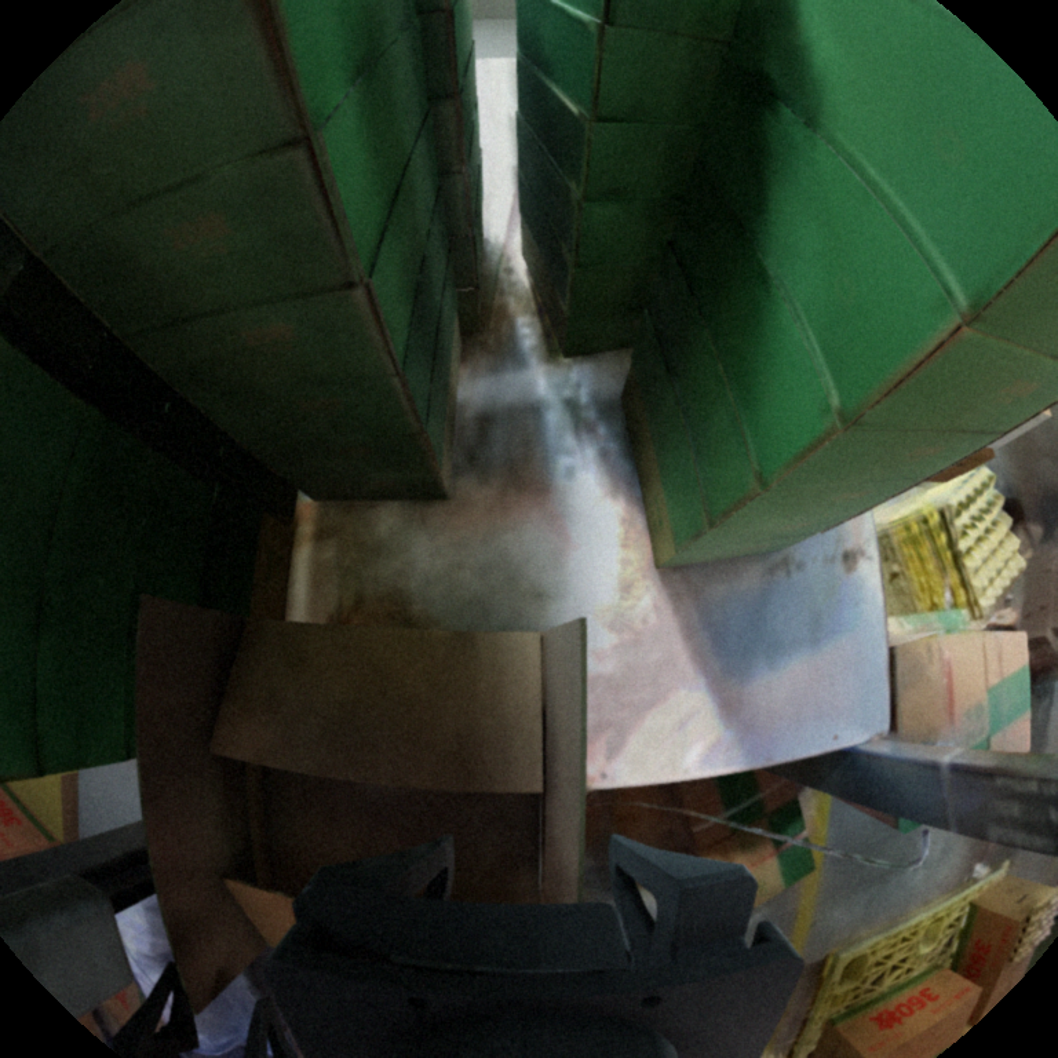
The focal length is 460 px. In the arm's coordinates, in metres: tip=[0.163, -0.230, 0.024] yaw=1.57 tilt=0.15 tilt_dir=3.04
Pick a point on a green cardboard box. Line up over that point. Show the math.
Green cardboard box: pixel (763, 371)
Spot straight below the gripper: (528, 783)
Offset right in the image: about 0.141 m
Offset up in the image: about 0.236 m
Image right, in the arm's axes = (cos(yaw), sin(yaw)) = (cos(1.57), sin(1.57)) = (0.001, 1.000)
Image up, in the arm's axes = (-sin(yaw), cos(yaw)) = (-1.000, 0.001)
Move = offset right * image right + offset up * image up = 0.141 * (0.001, 1.000) + 0.236 * (-1.000, 0.001) = (-0.236, 0.141) m
Goal = tip + move = (0.163, -0.230) + (-0.236, 0.141) = (-0.073, -0.089) m
Length of the move = sqrt((-0.236)^2 + 0.141^2) = 0.275 m
Lined up before moving (within 0.02 m)? 0.275 >= 0.02, so no
